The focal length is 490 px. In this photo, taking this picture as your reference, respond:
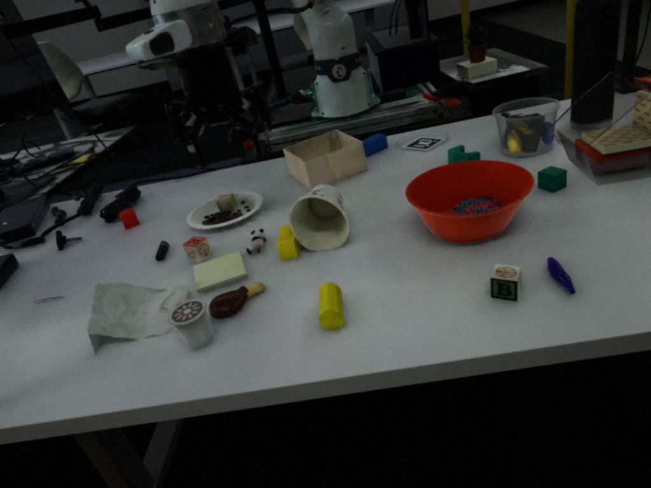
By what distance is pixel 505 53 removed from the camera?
5.366 ft

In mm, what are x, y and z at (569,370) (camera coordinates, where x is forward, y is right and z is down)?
(1345, 673, 350)

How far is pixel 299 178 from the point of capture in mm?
1013

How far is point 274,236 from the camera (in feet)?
2.731

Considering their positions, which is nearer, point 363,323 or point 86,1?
point 363,323

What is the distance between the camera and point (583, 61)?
2.850ft

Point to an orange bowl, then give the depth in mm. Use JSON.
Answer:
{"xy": [489, 176], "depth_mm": 750}

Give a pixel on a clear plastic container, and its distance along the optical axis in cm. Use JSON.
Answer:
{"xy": [581, 130], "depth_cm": 74.7}

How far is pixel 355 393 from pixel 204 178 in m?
0.757

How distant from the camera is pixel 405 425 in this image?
4.280ft

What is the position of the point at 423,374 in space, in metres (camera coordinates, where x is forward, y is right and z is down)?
(0.513, 0.103, 0.138)

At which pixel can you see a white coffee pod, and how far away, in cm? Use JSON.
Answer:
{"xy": [188, 312], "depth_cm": 59.7}

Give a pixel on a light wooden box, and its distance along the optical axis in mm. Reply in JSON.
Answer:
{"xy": [327, 160], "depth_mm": 953}

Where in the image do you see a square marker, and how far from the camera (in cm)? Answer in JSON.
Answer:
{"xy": [428, 140], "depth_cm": 106.4}

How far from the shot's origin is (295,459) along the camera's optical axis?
50.59 inches

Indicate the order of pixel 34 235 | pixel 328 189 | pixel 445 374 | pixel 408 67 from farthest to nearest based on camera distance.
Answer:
pixel 408 67 > pixel 34 235 > pixel 328 189 > pixel 445 374

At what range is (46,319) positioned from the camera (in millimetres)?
753

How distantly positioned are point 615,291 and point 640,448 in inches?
32.06

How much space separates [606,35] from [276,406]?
1.222 m

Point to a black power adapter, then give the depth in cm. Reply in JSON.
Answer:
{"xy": [13, 227], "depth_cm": 107.0}

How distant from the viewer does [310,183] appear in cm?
95.8

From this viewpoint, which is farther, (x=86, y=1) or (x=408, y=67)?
(x=408, y=67)

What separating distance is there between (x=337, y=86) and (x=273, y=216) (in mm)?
486
